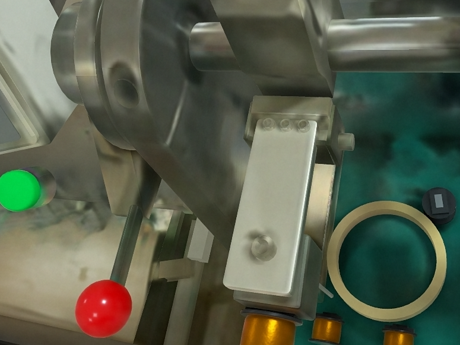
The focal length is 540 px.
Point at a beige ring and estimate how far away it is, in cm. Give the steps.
Pixel: (394, 316)
Opposite edges: (386, 200), (386, 321)
Span in the image = 321 - 200 = 121 px
Real span ~ 10.3 cm
Depth = focal length * real span / span in the image = 540 * 10.3 / 121 = 46.0 cm
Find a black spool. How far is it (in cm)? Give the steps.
Pixel: (441, 212)
Opposite edges: (438, 187), (438, 224)
Span in the image = 224 - 187 = 37 px
Real span ~ 3.4 cm
Depth = focal length * real span / span in the image = 540 * 3.4 / 37 = 49.6 cm
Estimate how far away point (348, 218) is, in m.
0.490
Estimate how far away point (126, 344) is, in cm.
107.1
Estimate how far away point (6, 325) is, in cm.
102.0
